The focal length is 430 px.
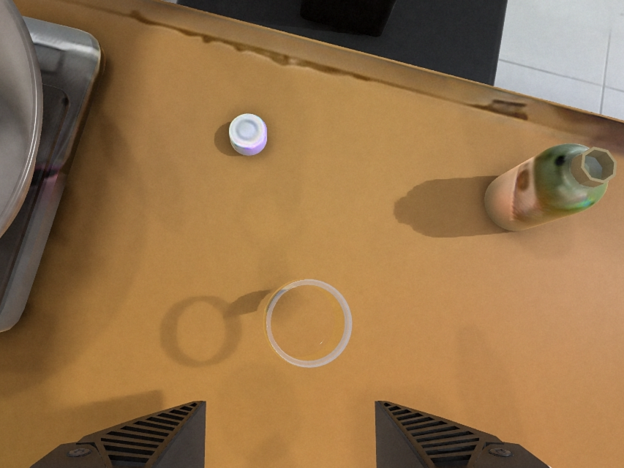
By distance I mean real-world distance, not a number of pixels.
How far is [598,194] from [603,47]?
1.245 m

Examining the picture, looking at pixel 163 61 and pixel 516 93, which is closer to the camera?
pixel 163 61

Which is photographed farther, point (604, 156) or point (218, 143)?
point (218, 143)

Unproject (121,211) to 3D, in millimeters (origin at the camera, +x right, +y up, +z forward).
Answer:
(-115, 13, 256)

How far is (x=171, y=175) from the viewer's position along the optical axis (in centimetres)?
26.3

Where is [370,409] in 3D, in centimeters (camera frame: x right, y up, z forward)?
(3.3, -10.1, 25.2)

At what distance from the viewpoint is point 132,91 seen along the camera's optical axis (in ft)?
0.885

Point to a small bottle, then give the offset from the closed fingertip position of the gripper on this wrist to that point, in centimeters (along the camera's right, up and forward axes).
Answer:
[579,175], offset (13.5, 10.1, 5.7)

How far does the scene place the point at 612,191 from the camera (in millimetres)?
292

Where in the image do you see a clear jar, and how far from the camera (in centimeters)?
[311, 333], 25.6 centimeters

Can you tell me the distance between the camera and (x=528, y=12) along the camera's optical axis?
1.182 meters

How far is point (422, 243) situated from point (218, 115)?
0.152 m

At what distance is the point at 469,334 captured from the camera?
26.6cm

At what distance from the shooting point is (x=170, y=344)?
24.6cm

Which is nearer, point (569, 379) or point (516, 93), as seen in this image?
point (569, 379)

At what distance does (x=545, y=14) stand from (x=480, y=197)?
118.2 centimetres

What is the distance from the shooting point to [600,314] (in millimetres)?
277

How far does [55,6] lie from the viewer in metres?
0.274

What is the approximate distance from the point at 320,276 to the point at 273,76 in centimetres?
13.3
